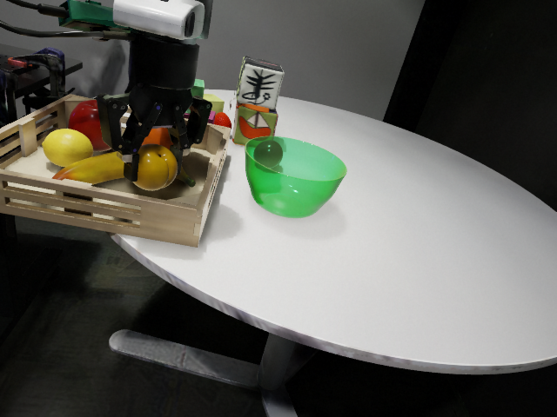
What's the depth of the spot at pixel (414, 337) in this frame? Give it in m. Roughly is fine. 0.41
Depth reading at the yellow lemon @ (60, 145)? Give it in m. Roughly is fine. 0.51
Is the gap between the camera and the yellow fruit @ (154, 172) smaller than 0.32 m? Nope
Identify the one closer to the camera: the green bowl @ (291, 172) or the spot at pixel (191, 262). spot at pixel (191, 262)
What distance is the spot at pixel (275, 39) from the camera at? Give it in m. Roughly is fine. 1.63
